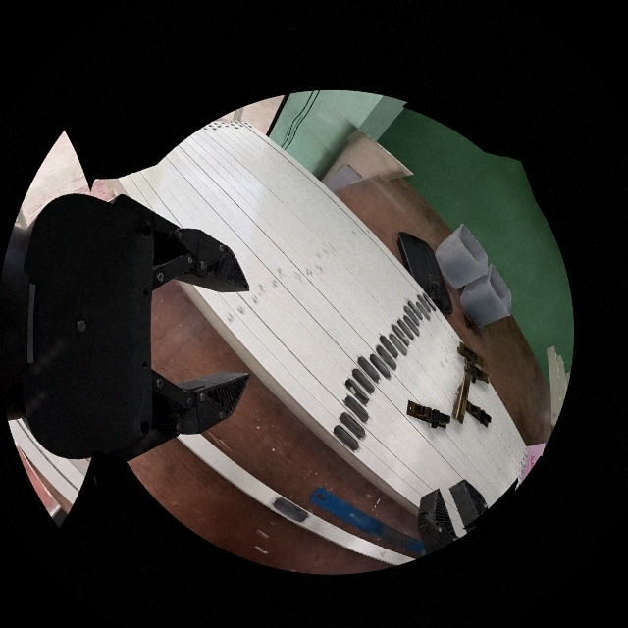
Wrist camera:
depth of the spot at pixel (354, 163): 79 centimetres.
the spot at pixel (336, 175) z distance from camera: 86 centimetres.
the blue saw blade near (355, 520)/the spot at pixel (532, 458) closer to camera: The blue saw blade near (355, 520).
measured depth of the long white metal profile near (256, 355): 27 centimetres.
the spot at pixel (180, 378)/the spot at pixel (459, 181) closer to camera: The spot at pixel (180, 378).
real distance the blue saw blade near (355, 520) to the long white metal profile near (256, 355): 27 centimetres.
straight-line distance the spot at pixel (459, 181) to the spot at pixel (532, 458): 148 centimetres.
